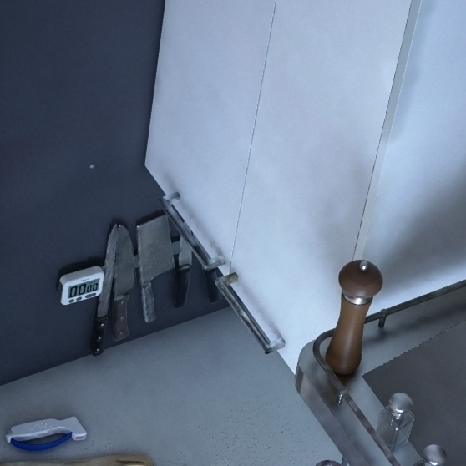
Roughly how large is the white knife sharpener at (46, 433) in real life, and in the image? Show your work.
Actual size ~ 13.8 cm
Opposite edges: (8, 441), (82, 427)
Size in pixels = sqrt((82 - 8)**2 + (441 - 427)**2) = 75 px
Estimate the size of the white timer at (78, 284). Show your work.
Actual size ~ 8.4 cm
Opposite edges: (58, 291), (103, 278)
Size in pixels = sqrt((103 - 58)**2 + (291 - 278)**2) = 47 px
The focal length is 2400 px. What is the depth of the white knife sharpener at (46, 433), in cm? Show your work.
Depth = focal length * actual size / size in pixels = 2400 * 13.8 / 75 = 441.6 cm
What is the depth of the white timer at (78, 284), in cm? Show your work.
Depth = focal length * actual size / size in pixels = 2400 * 8.4 / 47 = 428.9 cm
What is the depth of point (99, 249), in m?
4.340
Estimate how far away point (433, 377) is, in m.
3.476
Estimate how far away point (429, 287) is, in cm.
378.2
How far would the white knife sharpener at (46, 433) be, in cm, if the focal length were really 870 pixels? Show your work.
Depth = focal length * actual size / size in pixels = 870 * 13.8 / 75 = 160.1 cm
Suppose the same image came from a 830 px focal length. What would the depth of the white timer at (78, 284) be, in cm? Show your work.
Depth = focal length * actual size / size in pixels = 830 * 8.4 / 47 = 148.3 cm
